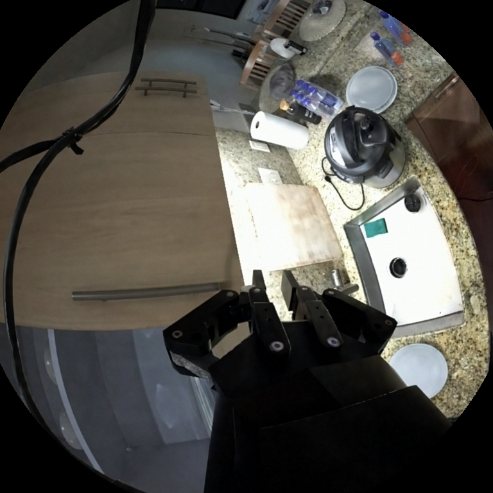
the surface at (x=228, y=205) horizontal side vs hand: left
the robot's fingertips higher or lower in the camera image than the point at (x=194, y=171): lower
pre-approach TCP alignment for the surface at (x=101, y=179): left 28.6 cm and up 12.6 cm
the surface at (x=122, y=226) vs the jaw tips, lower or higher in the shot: higher
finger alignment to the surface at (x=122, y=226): left 21.3 cm and up 4.0 cm
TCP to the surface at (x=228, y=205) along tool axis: 18.9 cm
